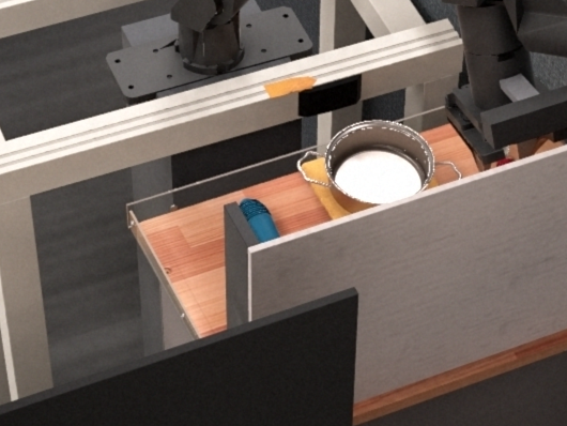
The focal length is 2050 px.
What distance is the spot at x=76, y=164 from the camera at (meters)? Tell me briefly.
Somewhere near 1.96 m.
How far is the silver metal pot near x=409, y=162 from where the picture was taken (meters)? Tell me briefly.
Maybe 1.92 m.
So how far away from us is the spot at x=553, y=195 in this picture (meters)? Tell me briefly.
1.65 m, roughly.
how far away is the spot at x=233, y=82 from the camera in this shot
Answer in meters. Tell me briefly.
Roughly 2.01 m.
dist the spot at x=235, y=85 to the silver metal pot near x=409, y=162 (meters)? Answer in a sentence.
I'd say 0.20 m.
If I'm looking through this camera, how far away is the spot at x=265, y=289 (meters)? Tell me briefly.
1.58 m or so.
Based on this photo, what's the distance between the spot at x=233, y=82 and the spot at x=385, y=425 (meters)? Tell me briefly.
About 0.40 m, straight-line.
